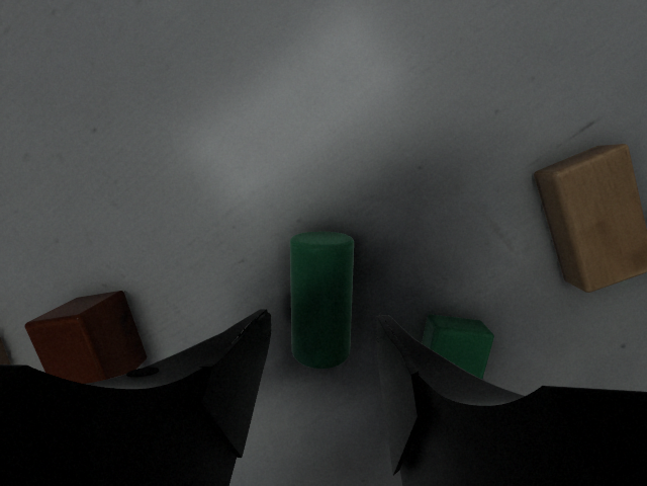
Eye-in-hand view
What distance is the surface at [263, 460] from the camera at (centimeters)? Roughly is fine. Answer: The camera is 20 centimeters from the surface at [263, 460].
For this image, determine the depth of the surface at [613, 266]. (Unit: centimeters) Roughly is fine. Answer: That's 14 centimeters.
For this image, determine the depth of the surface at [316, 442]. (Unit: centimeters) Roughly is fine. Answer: 20 centimeters, roughly.
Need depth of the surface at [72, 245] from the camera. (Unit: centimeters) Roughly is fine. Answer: Maybe 17 centimeters.
